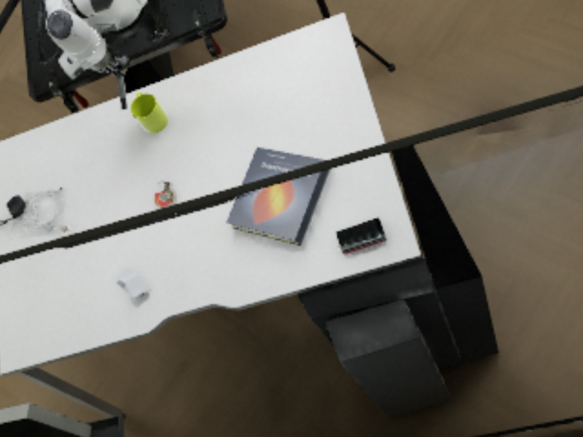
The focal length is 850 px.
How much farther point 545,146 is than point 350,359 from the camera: 2.8 feet.
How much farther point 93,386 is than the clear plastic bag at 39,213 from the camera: 1.8 feet.
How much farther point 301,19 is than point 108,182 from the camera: 3.2 feet.
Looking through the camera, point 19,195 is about 8.2 feet away.
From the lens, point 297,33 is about 8.2 feet away.
